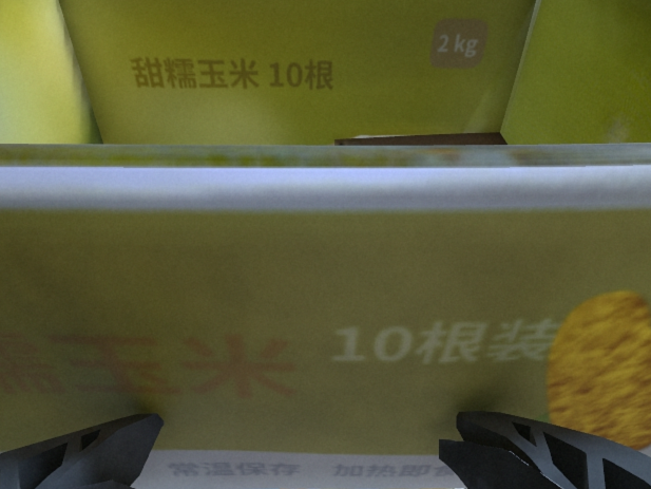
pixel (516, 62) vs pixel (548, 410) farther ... pixel (516, 62)
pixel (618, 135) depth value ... 20.2cm
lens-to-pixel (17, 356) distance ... 9.7cm
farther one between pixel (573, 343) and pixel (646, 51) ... pixel (646, 51)
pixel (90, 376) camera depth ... 10.2cm
